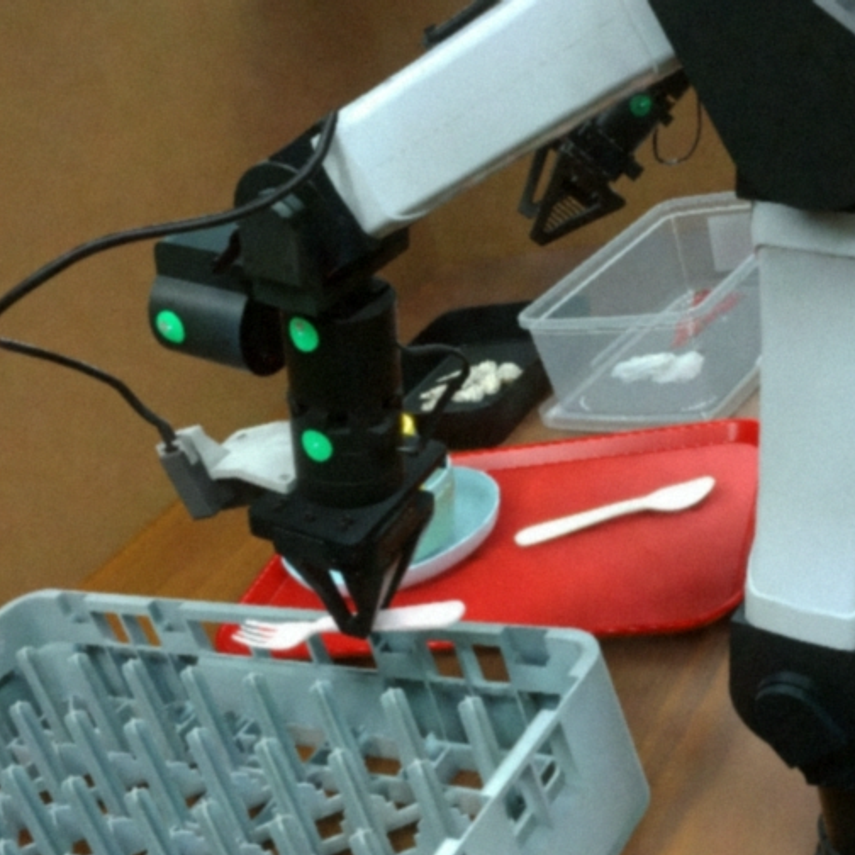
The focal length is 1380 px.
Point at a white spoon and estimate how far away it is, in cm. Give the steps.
Pixel: (684, 491)
Endpoints: (515, 542), (712, 487)
Size in pixels = sqrt((712 - 515)**2 + (542 - 487)**2) = 205 px
Physical size ~ 15.7 cm
Depth = focal length * physical size / size in pixels = 1380 * 15.7 / 205 = 105.7 cm
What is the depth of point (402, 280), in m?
1.76
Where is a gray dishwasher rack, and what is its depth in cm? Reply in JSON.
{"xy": [543, 833], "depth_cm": 68.9}
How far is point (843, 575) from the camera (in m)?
0.56
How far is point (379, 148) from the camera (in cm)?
56.8
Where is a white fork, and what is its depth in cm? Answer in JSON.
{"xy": [440, 620], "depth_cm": 73.6}
